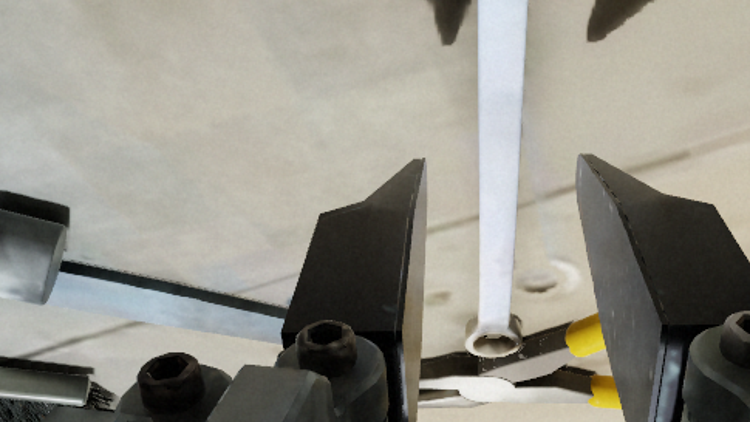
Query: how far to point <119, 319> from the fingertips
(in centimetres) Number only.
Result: 14.6
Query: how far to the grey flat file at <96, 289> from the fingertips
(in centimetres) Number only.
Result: 13.0
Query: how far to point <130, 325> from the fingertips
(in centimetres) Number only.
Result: 14.7
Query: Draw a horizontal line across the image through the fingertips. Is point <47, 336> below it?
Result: yes
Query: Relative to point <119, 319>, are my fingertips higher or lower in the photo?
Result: higher
